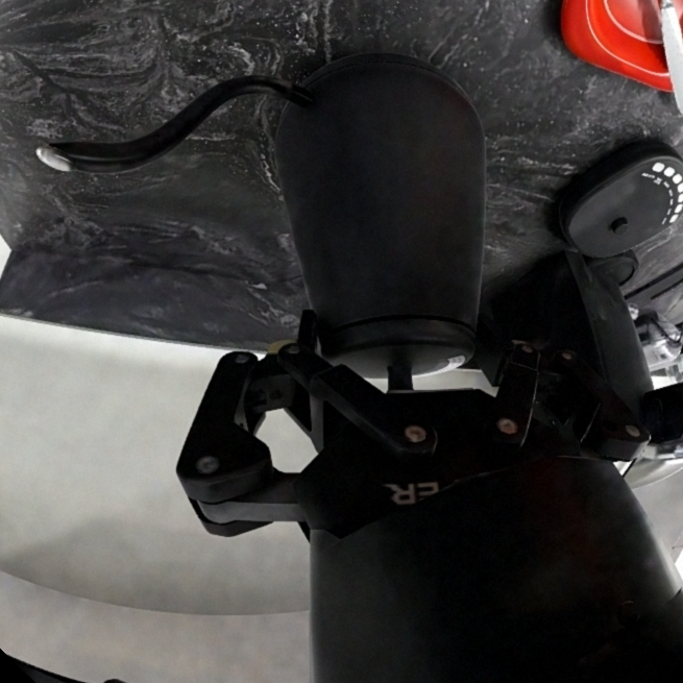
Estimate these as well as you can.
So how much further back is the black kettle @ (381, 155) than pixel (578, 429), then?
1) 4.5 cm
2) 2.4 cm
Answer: 2)
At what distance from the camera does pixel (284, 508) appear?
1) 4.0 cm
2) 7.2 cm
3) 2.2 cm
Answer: 2)
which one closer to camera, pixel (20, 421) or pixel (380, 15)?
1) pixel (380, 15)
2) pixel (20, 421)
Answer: 1)
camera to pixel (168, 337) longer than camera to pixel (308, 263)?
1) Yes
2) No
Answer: 1)
